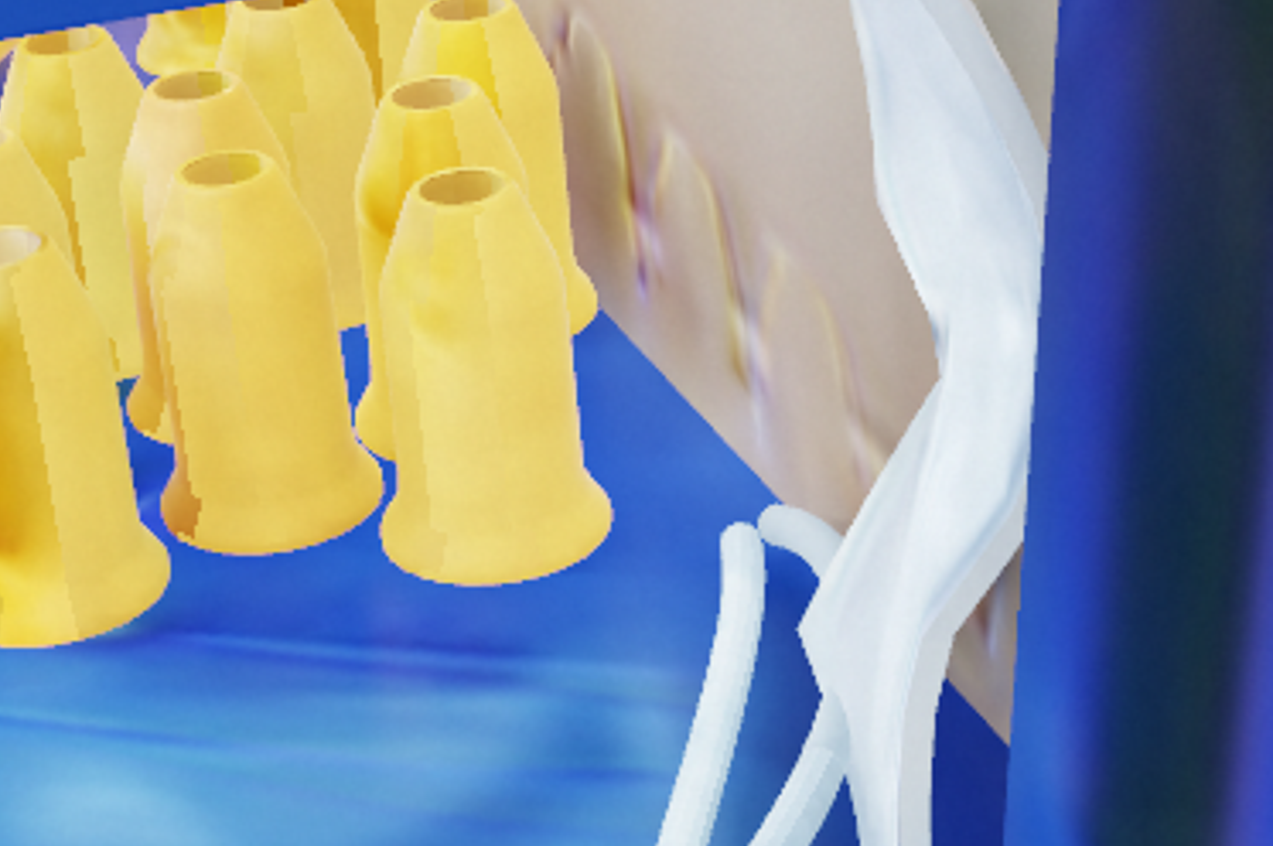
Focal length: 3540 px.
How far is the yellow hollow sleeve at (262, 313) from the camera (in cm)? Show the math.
Real span: about 5.9 cm
Endpoints: (255, 150), (274, 552)
Span in the image = sqrt((274 - 255)^2 + (552 - 150)^2) = 402 px
Distance from the camera = focal length * real span / span in the image = 3540 * 5.9 / 402 = 52.0 cm
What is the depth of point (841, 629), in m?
0.441
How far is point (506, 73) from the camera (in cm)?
55.7
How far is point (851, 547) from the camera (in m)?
0.442
